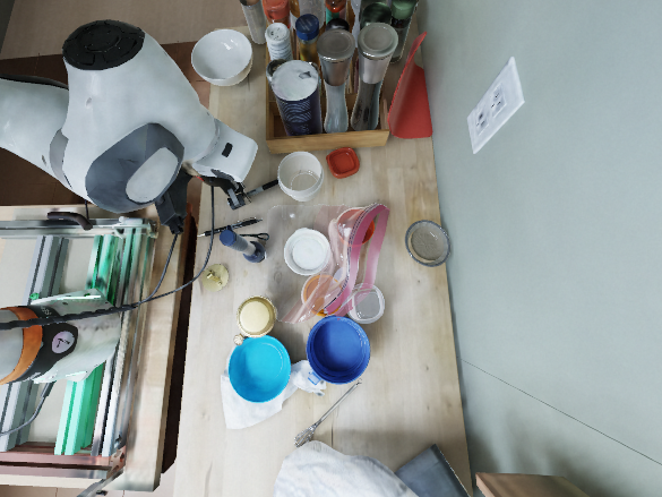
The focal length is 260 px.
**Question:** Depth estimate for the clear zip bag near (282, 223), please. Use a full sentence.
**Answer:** The range from the camera to the clear zip bag near (282, 223) is 55.1 cm.

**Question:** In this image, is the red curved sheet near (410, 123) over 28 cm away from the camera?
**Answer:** Yes.

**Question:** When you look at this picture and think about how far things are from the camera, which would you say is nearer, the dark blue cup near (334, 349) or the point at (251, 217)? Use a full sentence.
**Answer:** In the comparison between the dark blue cup near (334, 349) and the point at (251, 217), the closer to the camera is the dark blue cup near (334, 349).

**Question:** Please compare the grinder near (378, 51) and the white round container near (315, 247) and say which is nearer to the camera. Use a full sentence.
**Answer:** Between the grinder near (378, 51) and the white round container near (315, 247), the one that comes first in depth is the grinder.

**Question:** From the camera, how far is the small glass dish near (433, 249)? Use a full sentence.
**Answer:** The small glass dish near (433, 249) has a depth from the camera of 53.0 cm.

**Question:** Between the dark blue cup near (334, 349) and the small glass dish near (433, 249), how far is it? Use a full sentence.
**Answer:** Between the small glass dish near (433, 249) and the dark blue cup near (334, 349), the distance is 28.0 cm.

